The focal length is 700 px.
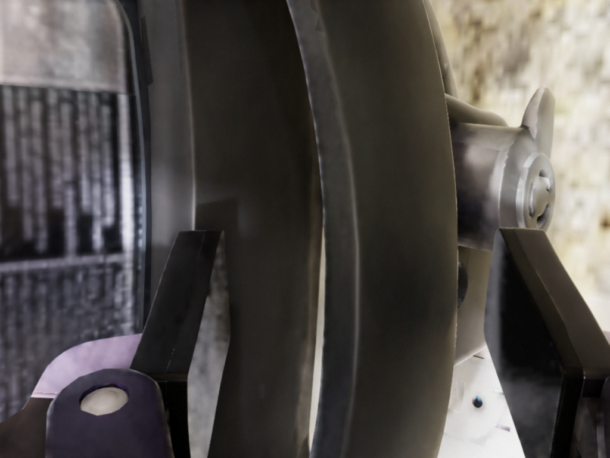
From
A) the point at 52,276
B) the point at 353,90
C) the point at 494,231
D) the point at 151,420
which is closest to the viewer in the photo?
the point at 151,420

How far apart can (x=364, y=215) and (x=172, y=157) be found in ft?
0.151

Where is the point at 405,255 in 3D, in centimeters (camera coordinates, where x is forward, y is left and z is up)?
(10.9, -1.6, -0.4)

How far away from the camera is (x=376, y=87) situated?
0.351ft

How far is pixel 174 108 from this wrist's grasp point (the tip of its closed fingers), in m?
0.047

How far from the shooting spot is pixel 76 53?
12.5cm

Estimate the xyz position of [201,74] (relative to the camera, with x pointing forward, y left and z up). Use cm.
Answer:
(13.0, 1.9, 2.9)

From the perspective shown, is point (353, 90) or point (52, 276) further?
point (52, 276)

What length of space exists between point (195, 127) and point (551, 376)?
7.6 centimetres

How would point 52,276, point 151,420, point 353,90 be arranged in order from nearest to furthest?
point 151,420
point 353,90
point 52,276

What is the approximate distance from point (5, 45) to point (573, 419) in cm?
10.4

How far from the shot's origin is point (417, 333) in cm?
11.3

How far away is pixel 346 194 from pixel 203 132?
0.039 metres

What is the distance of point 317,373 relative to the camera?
0.171 metres

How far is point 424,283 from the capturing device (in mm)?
113

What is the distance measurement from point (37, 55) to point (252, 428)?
83mm

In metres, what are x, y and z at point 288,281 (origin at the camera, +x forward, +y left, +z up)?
(0.146, 0.003, -0.011)

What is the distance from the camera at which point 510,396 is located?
105 mm

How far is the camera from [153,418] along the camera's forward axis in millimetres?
70

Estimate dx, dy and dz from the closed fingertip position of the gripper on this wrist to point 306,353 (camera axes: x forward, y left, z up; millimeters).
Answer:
(34, 9, -19)

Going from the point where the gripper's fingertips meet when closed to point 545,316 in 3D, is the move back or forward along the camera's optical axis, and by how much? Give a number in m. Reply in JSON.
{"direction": "back", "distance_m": 0.029}

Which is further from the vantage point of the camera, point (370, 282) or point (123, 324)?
point (123, 324)

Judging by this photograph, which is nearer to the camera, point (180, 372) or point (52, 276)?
point (180, 372)

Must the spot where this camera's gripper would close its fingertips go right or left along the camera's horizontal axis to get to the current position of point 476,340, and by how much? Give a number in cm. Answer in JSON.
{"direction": "right", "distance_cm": 4.2}

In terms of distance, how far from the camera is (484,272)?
0.679 ft

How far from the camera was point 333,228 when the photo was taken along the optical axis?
0.106 metres

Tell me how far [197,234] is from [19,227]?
0.111ft
